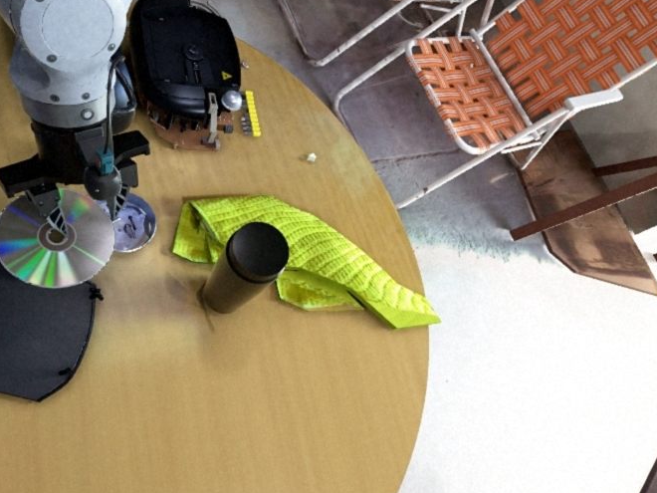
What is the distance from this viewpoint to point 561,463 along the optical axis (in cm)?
178.2

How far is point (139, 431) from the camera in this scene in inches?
23.28

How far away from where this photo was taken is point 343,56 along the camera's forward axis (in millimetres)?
2125

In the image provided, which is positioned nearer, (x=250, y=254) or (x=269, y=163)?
(x=250, y=254)

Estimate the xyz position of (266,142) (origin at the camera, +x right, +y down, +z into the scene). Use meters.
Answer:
(-0.104, -0.171, 0.836)

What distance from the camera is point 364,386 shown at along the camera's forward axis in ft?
2.428

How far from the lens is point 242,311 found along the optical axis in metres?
0.704

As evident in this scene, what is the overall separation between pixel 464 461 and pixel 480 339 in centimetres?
43.0

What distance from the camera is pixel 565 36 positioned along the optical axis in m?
1.816

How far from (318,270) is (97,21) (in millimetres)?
459

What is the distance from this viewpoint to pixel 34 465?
0.535 m

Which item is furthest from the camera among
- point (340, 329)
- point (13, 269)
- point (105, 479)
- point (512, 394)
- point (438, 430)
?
point (512, 394)

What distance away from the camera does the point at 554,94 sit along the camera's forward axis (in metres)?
1.835

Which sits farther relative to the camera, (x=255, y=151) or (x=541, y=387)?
(x=541, y=387)

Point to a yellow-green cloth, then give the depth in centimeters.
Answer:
[208, 222], 70.8 centimeters

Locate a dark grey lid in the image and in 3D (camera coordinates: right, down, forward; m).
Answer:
[38,336], at (-0.336, 0.104, 0.577)

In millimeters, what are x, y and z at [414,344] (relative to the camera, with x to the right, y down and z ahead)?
(135, 154, 807)

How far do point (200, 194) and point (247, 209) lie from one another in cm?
7.3

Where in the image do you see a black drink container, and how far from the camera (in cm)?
(268, 254), 56.3 cm

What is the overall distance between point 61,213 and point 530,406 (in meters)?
1.746
